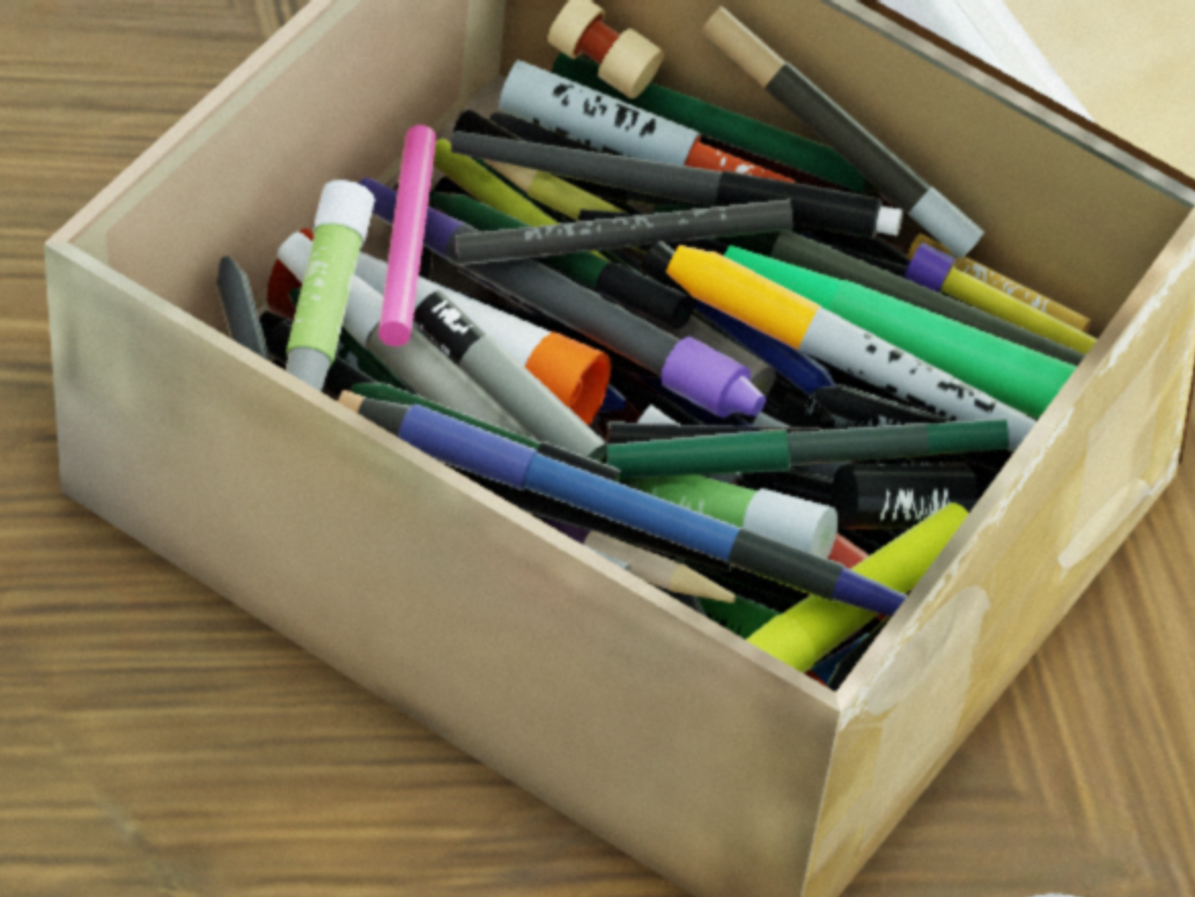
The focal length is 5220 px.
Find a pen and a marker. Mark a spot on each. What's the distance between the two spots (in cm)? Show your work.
Pen: at (668, 454), depth ≈ 134.8 cm
Marker: at (317, 352), depth ≈ 135.2 cm
Gap across the image ≈ 9.5 cm
Depth gap = 135.2 − 134.8 = 0.4 cm
Distance = √(gap across the image² + depth gap²) = √(9.5² + 0.4²) = 9.5 cm
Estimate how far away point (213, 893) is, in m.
1.327
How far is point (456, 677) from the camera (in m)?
1.333
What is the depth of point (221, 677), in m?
1.364
